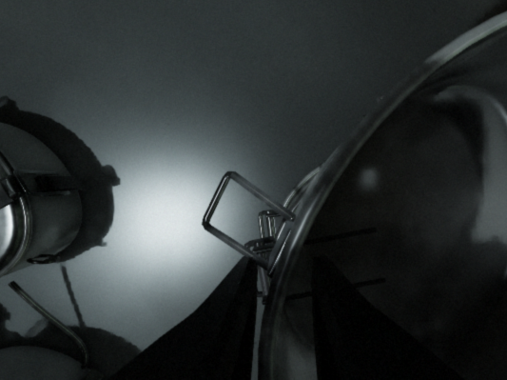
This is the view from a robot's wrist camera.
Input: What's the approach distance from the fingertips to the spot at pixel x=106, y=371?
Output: about 7.9 cm
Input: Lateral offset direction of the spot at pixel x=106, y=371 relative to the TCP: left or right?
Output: left
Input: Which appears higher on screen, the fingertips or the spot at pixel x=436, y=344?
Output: the fingertips
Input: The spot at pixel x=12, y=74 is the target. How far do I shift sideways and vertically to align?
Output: left by 27.1 cm, up by 5.0 cm
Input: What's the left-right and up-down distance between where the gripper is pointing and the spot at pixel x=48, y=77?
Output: left by 23.7 cm, up by 4.8 cm
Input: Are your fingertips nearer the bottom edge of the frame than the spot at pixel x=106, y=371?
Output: no
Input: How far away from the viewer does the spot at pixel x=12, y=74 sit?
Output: about 25.8 cm
